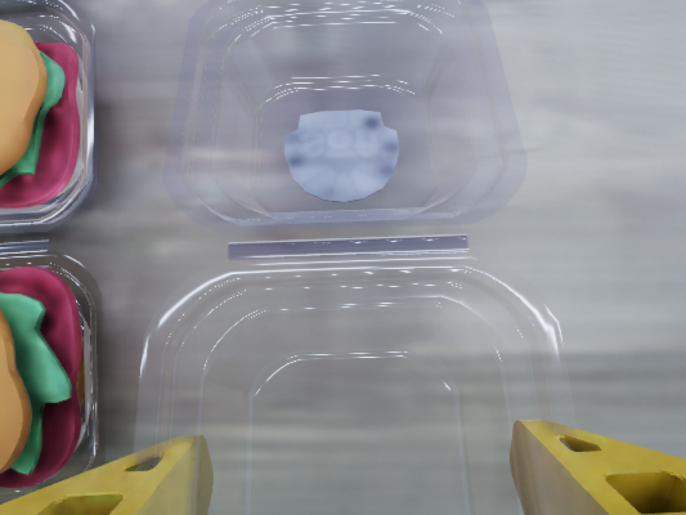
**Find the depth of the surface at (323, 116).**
13.7 centimeters.

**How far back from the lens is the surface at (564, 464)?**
7.2 centimeters.

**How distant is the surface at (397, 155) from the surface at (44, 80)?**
11.0 centimeters.

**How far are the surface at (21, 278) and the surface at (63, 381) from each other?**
3.6 centimeters.

